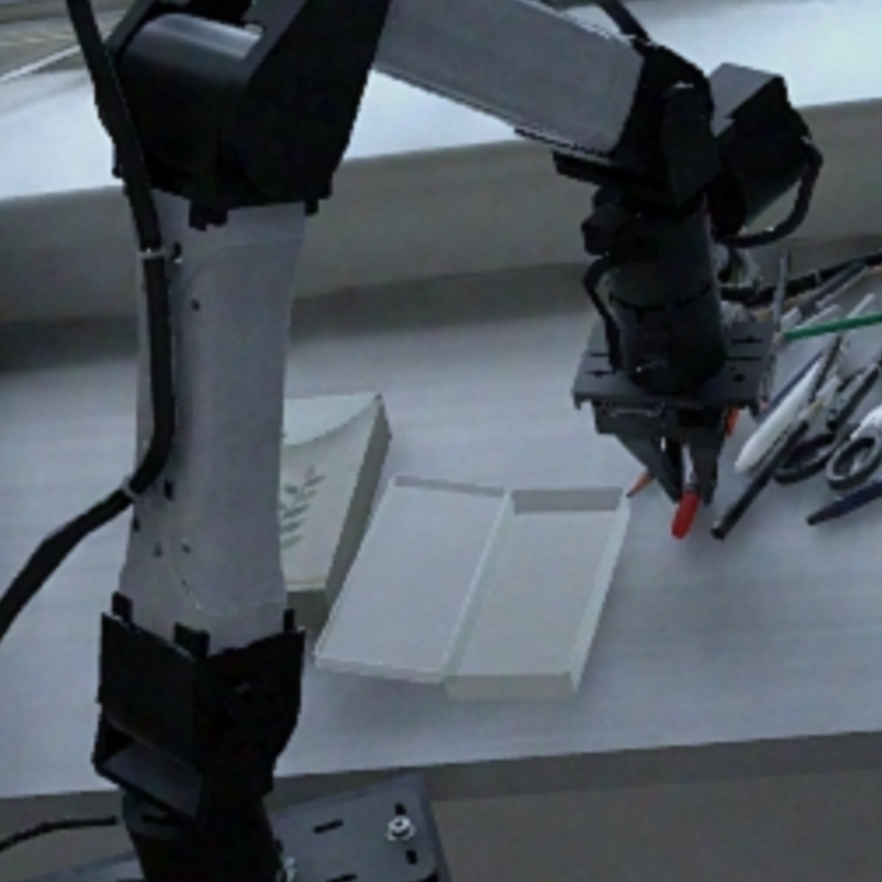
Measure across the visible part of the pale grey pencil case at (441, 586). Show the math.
Real size ≈ 14.3 cm
Edge pixels: (346, 581), (604, 597)
Apparent size = sqrt((604 - 346)^2 + (597 - 581)^2) = 258 px
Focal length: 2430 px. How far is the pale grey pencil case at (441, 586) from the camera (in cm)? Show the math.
Distance = focal length * real size / apparent size = 2430 * 14.3 / 258 = 134.7 cm
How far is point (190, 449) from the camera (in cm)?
101.8
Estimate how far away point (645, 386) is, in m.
1.272
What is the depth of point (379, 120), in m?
1.587
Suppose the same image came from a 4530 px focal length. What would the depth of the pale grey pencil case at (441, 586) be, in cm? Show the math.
Distance = focal length * real size / apparent size = 4530 * 14.3 / 258 = 251.1 cm
